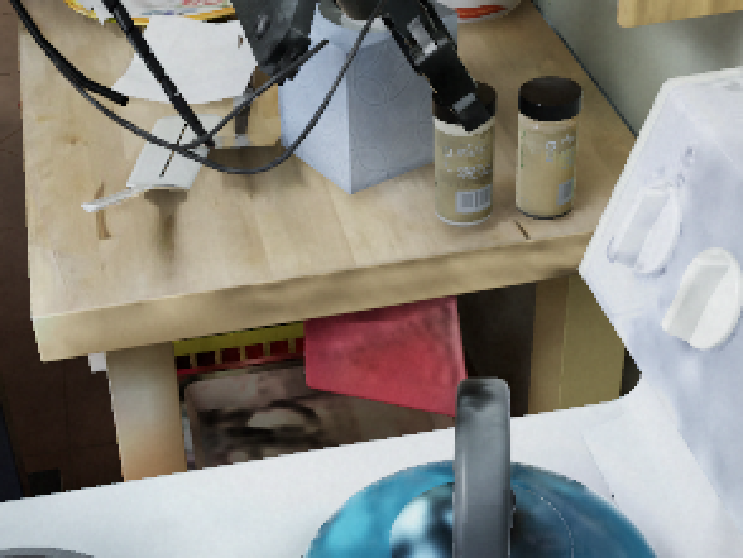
Please work out how wide the ginger jar at pixel (542, 180) is. In millimeters, please. Say it as you would aloud. Forty-five millimetres
Planning a pinch grasp: is the spice jar at pixel (453, 155) narrower than the 100 millimetres finger gap? True or false? True
Would you say the spice jar at pixel (453, 155) or the spatula at pixel (150, 170) is farther from the camera? The spatula
distance camera the ginger jar at pixel (542, 180)
In millimeters, please. Say it as you would aloud. One thousand ninety-four millimetres
